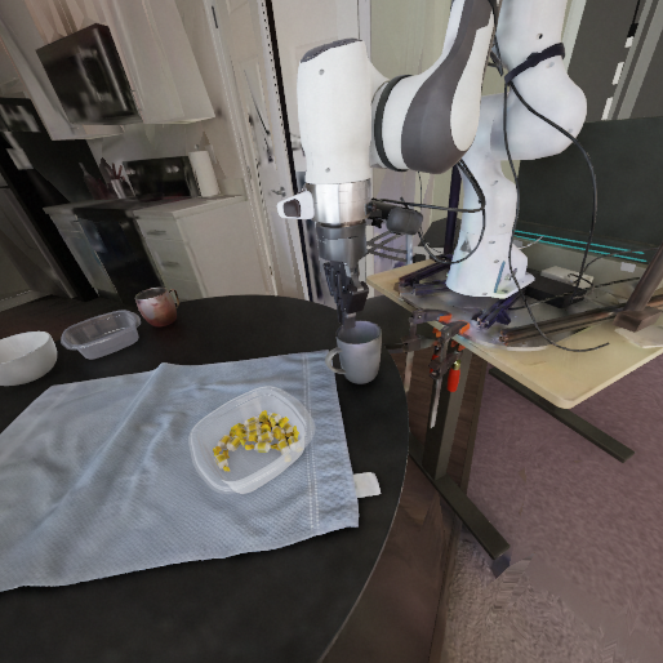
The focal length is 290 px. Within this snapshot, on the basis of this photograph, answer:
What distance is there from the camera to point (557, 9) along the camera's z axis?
0.47m

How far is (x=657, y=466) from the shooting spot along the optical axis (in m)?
1.11

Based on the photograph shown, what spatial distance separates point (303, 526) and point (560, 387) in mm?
491

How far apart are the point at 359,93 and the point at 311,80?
52 millimetres

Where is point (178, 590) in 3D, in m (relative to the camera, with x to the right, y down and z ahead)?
(-0.177, 0.303, 0.336)

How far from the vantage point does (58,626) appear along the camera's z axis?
321 mm

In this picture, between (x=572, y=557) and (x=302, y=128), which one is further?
(x=572, y=557)

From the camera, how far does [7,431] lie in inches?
22.94

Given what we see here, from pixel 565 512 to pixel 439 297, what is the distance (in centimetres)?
94.1

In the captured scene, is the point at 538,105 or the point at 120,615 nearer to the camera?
the point at 120,615

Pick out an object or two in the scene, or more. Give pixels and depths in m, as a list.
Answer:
- copper mug (161, 315): 0.878 m
- empty clear plastic container (99, 341): 0.755 m
- white bowl (16, 354): 0.774 m

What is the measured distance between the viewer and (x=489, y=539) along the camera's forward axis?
94.4cm

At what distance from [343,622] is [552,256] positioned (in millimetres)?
986

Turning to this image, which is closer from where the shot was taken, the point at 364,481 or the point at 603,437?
the point at 364,481

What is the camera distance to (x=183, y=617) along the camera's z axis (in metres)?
0.32

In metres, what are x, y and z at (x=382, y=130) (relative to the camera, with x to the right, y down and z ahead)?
(0.064, -0.243, 0.369)

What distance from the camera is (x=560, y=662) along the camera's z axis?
71.1 centimetres

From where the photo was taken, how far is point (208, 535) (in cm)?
38.0
